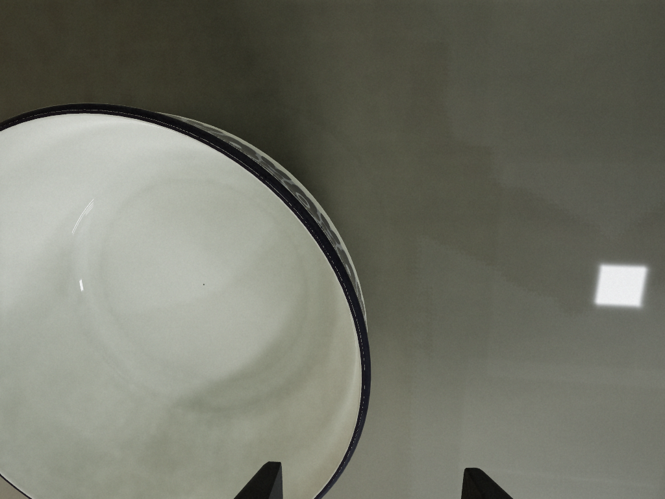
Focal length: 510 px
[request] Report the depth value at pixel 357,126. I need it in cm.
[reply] Approx. 19.3 cm.
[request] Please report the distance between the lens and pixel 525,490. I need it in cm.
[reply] Approx. 23.1 cm.
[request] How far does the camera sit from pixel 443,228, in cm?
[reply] Approx. 20.0 cm.
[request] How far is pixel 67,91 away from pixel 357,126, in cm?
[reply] Approx. 11.9 cm.
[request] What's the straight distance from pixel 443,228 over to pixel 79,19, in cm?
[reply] Approx. 16.2 cm.
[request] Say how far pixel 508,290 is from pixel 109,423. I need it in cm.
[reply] Approx. 17.5 cm.
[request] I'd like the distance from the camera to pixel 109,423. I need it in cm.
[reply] Approx. 21.7 cm.
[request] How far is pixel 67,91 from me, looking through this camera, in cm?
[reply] Approx. 20.7 cm.
